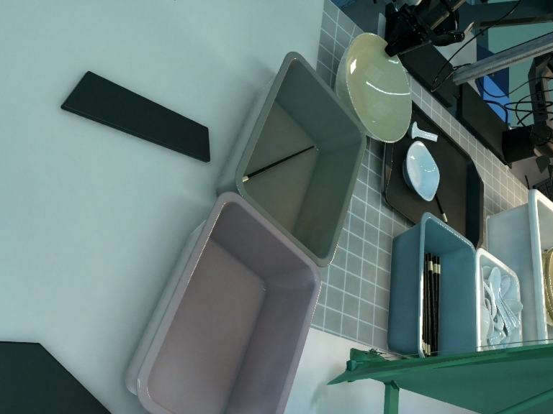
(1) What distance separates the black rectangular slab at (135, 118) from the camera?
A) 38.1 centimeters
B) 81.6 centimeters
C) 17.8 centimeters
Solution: B) 81.6 centimeters
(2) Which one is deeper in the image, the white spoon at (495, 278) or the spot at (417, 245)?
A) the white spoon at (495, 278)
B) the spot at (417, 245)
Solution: A) the white spoon at (495, 278)
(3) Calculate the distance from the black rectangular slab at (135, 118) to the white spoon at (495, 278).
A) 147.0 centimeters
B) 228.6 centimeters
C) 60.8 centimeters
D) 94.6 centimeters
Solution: D) 94.6 centimeters
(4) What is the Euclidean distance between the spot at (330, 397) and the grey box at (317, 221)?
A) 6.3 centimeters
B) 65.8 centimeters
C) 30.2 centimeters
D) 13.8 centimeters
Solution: C) 30.2 centimeters
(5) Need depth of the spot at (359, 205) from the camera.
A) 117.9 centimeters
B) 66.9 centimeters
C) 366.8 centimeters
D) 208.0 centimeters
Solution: A) 117.9 centimeters
